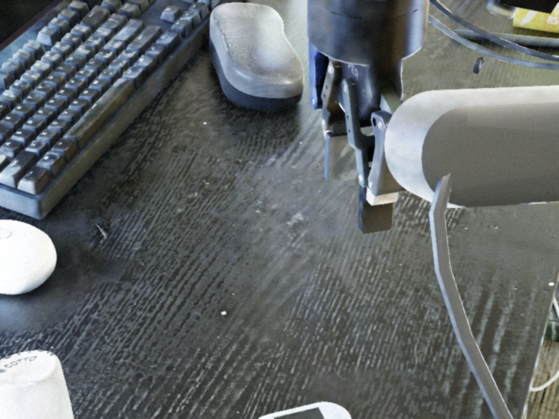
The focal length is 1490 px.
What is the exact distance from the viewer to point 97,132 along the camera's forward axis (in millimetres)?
1306

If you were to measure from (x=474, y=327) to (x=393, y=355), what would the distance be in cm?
7.1

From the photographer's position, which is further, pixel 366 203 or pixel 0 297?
pixel 0 297

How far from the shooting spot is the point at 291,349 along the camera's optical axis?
3.615ft

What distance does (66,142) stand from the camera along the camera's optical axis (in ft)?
4.173

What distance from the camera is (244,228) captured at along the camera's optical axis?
4.026 ft

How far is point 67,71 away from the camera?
1.362 m

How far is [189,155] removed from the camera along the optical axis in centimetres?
131.6

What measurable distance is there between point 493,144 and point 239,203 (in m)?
0.865

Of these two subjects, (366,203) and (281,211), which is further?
(281,211)

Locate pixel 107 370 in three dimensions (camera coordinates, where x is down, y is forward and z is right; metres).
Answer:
(0.117, 1.082, -0.125)

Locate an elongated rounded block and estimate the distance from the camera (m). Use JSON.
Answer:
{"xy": [268, 62], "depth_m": 1.359}

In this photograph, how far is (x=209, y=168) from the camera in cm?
129.9

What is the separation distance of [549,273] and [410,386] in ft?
0.589

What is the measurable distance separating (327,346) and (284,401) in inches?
2.67

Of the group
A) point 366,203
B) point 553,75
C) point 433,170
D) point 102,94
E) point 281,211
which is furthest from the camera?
point 553,75

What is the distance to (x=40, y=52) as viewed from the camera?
1.390 meters

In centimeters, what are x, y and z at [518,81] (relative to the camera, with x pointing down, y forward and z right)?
(-12.2, 142.4, 22.9)
